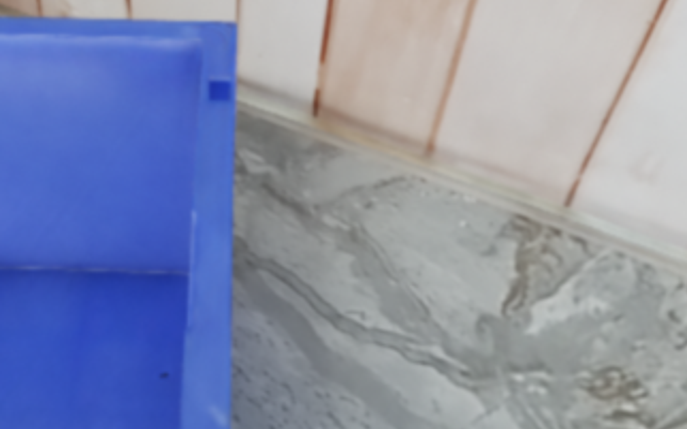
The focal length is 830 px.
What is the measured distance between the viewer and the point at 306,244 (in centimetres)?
35.6

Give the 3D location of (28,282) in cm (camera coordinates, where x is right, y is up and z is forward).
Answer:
(-12.6, -2.7, 31.6)

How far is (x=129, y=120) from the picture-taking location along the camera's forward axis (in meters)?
0.276

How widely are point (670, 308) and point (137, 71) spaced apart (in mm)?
234

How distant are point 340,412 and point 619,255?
5.90 inches

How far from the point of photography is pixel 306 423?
295 millimetres

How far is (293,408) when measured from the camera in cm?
29.8

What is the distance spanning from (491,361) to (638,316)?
68 millimetres

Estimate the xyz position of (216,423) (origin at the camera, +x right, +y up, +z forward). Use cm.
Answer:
(-2.6, -4.2, 16.4)

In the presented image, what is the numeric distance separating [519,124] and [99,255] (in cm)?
20.9

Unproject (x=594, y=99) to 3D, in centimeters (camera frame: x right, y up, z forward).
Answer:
(10.9, 5.0, 39.0)

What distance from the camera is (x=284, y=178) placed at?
1.259ft

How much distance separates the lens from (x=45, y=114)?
0.271m

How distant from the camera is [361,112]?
44.2cm

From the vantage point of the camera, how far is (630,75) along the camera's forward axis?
378 millimetres

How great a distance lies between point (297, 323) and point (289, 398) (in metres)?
0.035

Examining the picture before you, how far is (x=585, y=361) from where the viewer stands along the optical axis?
332mm
